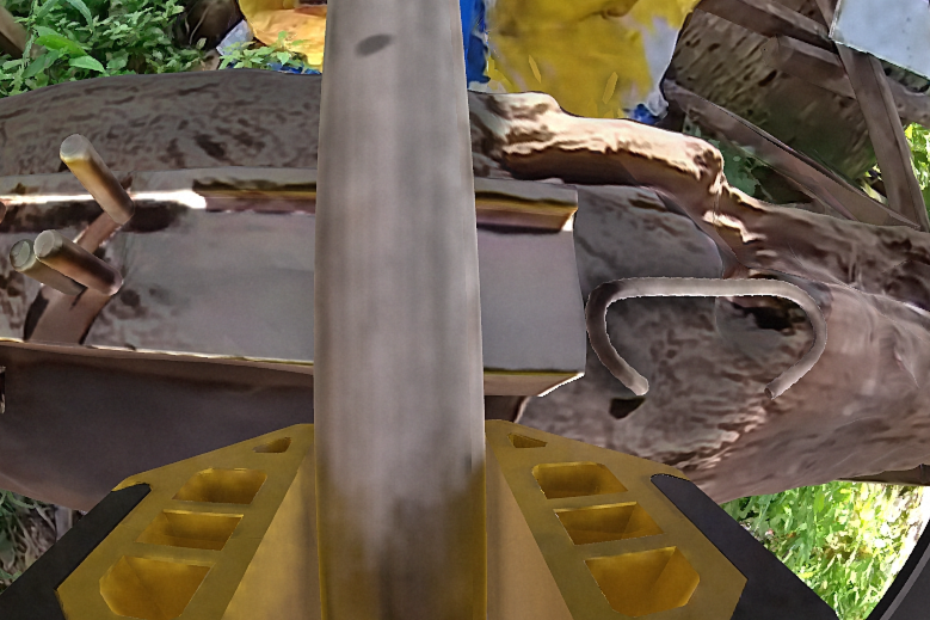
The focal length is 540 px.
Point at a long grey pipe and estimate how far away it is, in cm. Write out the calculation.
Location: (385, 29)
Edge pixels: (314, 323), (481, 321)
Apparent size = sqrt((481 - 314)^2 + (323 - 321)^2) = 167 px
Actual size ≈ 2.5 cm
Distance from the camera = focal length * actual size / apparent size = 540 * 2.5 / 167 = 8.1 cm
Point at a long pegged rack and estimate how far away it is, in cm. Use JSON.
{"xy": [6, 237], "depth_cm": 14.2}
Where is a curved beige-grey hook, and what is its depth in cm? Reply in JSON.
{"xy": [727, 287], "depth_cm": 21.1}
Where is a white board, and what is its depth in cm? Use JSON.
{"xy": [880, 12], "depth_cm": 42.5}
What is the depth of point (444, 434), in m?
0.073
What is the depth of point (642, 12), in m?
0.566
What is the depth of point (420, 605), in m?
0.068
